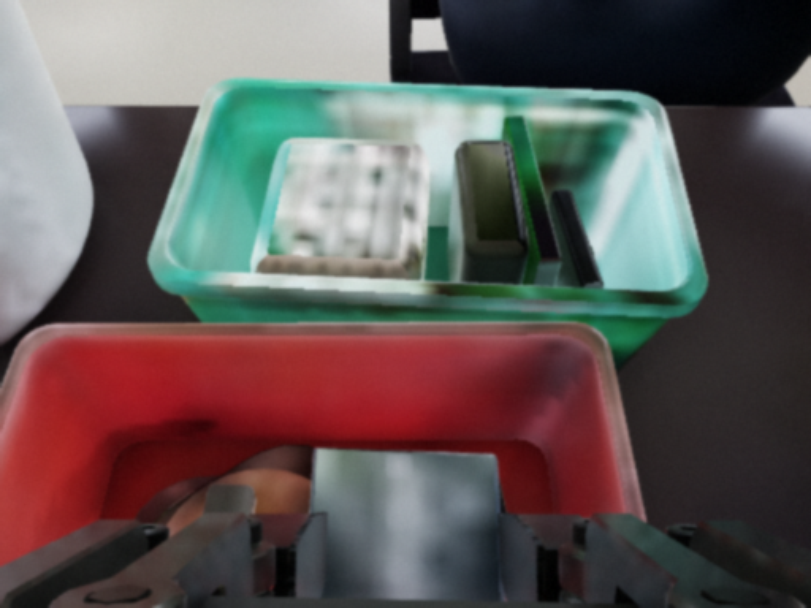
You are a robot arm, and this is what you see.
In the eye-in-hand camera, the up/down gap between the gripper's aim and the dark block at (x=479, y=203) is 86 millimetres up.
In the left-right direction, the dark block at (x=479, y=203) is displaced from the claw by 20 millimetres to the right.
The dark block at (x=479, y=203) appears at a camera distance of 201 millimetres.
